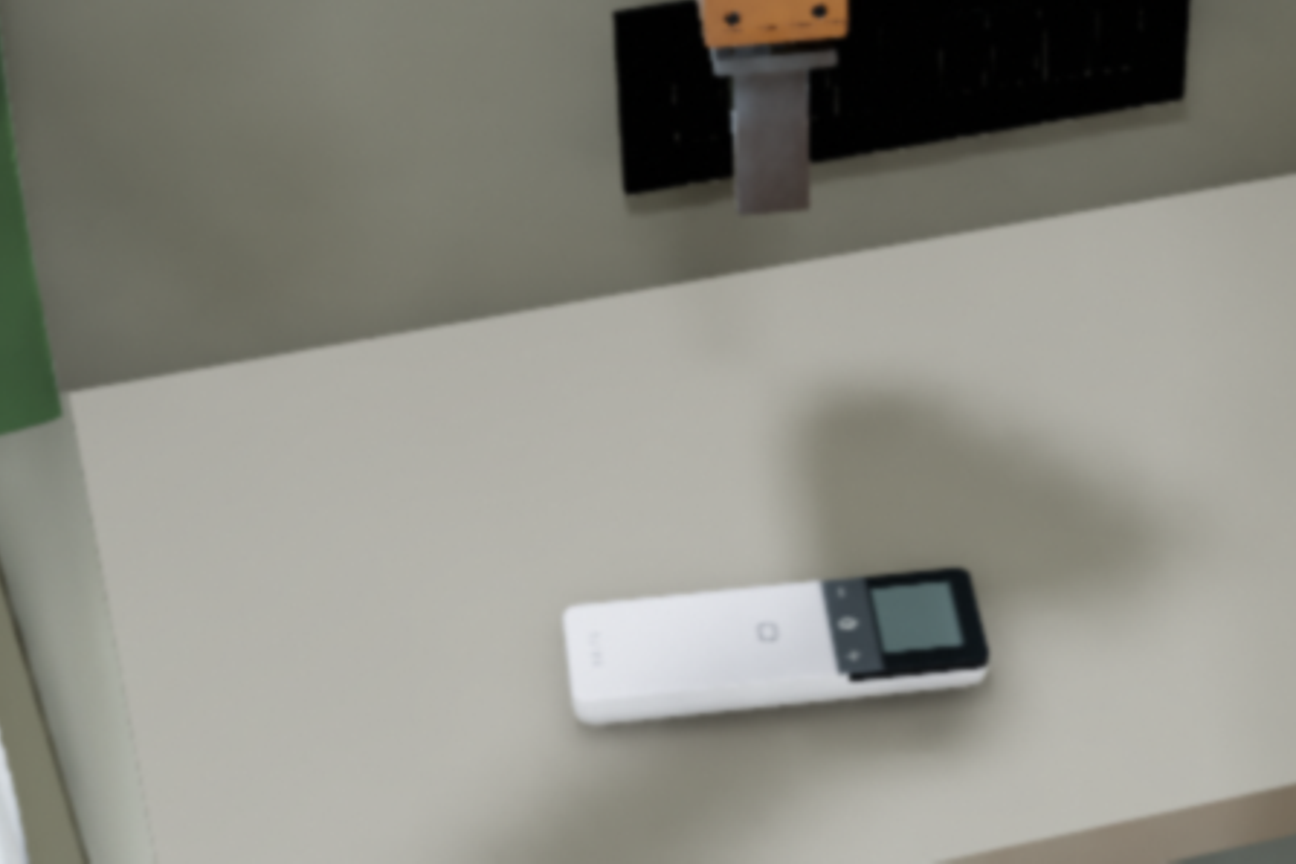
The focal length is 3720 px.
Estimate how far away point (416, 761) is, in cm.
147.4
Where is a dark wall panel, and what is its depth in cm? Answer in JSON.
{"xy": [1080, 13], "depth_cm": 167.8}
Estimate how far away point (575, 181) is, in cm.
166.3
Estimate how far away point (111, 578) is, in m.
1.557
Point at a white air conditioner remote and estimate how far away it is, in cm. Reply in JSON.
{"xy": [624, 645], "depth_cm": 149.8}
